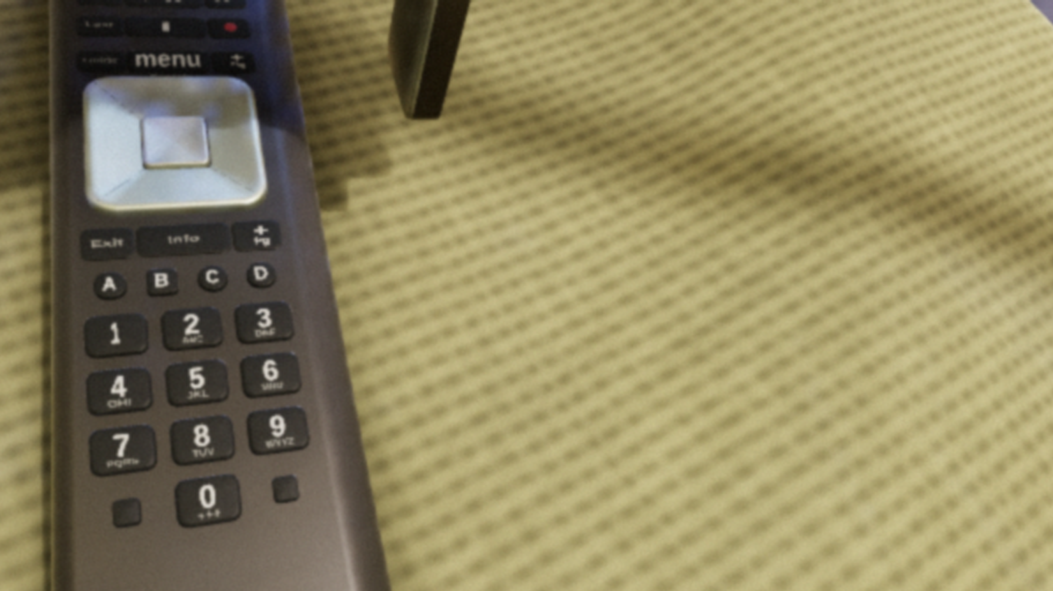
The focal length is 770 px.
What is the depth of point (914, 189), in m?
0.210
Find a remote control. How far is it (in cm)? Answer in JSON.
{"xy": [265, 475], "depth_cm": 13.5}
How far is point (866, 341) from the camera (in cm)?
18.5
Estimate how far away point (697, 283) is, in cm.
19.3
